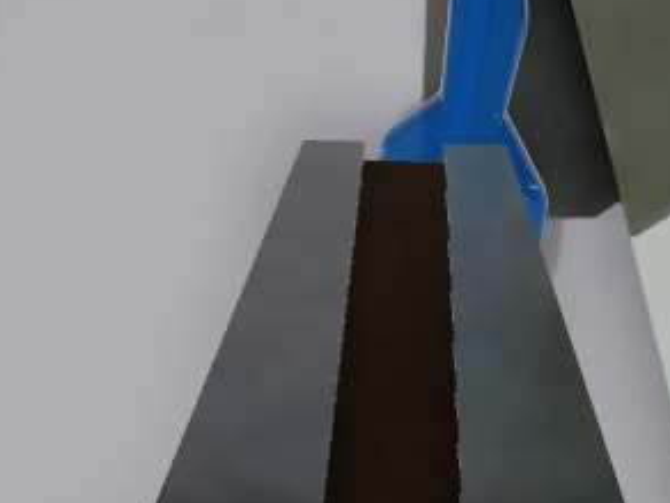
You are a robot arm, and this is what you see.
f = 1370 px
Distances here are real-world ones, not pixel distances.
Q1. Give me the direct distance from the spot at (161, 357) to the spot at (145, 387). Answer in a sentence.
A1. The distance separating the spot at (161, 357) and the spot at (145, 387) is roughly 0.003 m.

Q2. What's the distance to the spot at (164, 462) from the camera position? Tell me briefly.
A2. The depth at the spot at (164, 462) is 0.109 m.

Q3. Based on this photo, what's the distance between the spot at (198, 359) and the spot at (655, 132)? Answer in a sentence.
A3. A straight line from the spot at (198, 359) to the spot at (655, 132) would be 0.039 m long.

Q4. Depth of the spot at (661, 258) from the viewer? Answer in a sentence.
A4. The camera is separated from the spot at (661, 258) by 0.093 m.

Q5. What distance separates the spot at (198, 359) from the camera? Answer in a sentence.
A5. The range from the camera to the spot at (198, 359) is 0.105 m.

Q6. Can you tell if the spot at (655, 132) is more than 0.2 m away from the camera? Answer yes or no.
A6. No.

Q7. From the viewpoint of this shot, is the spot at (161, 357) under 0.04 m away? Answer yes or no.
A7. No.

